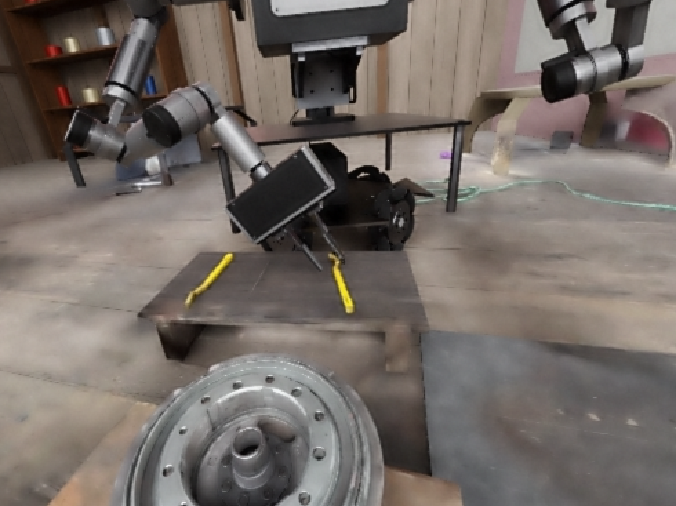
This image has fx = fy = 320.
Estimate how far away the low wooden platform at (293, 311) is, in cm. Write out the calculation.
True size ≈ 44.8 cm
Edges: (139, 311), (424, 311)
Apparent size = 424 - 139 = 285 px
Depth = focal length × true size / apparent size = 320 × 44.8 / 285 = 50.3 cm
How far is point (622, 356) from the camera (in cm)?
45.7
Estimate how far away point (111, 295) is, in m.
0.768
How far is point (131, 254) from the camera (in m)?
0.990
